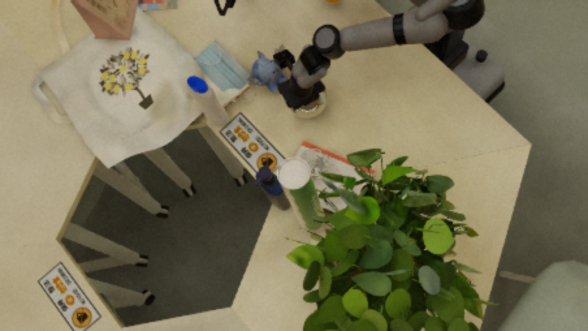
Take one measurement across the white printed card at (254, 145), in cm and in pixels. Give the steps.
Physical span ~ 9.9 cm
Endpoints: (242, 158), (267, 133)
Span in the image = sqrt((267 - 242)**2 + (158 - 133)**2) = 35 px
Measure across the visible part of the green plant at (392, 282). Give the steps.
Physical span ~ 34.8 cm
Endpoints: (303, 298), (471, 268)
Span in the image = sqrt((471 - 303)**2 + (298 - 268)**2) = 171 px
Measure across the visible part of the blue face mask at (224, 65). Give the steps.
Physical span ~ 9.4 cm
Endpoints: (210, 80), (233, 57)
Span in the image = sqrt((233 - 210)**2 + (80 - 57)**2) = 33 px
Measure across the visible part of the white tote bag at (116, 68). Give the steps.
Physical span ~ 40.1 cm
Endpoints: (66, 123), (157, 24)
Span in the image = sqrt((157 - 66)**2 + (123 - 24)**2) = 134 px
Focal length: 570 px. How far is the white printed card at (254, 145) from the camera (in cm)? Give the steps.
Distance from the camera = focal length * physical span / span in the image = 570 * 9.9 / 35 = 161.2 cm
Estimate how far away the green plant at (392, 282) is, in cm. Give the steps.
Distance from the camera = focal length * physical span / span in the image = 570 * 34.8 / 171 = 116.0 cm
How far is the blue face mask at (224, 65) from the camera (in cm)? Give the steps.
Distance from the camera = focal length * physical span / span in the image = 570 * 9.4 / 33 = 162.4 cm
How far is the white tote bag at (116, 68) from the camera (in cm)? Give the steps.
Distance from the camera = focal length * physical span / span in the image = 570 * 40.1 / 134 = 170.6 cm
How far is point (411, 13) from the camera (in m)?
1.157
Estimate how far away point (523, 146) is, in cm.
149.1
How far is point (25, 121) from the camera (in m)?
1.683
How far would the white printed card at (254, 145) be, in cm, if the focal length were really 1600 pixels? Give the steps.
Distance from the camera = focal length * physical span / span in the image = 1600 * 9.9 / 35 = 452.6 cm
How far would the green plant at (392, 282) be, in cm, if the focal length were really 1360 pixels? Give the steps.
Distance from the camera = focal length * physical span / span in the image = 1360 * 34.8 / 171 = 276.8 cm
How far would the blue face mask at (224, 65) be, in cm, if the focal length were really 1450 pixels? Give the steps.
Distance from the camera = focal length * physical span / span in the image = 1450 * 9.4 / 33 = 413.0 cm
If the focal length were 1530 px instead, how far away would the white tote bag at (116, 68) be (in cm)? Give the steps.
Distance from the camera = focal length * physical span / span in the image = 1530 * 40.1 / 134 = 457.9 cm
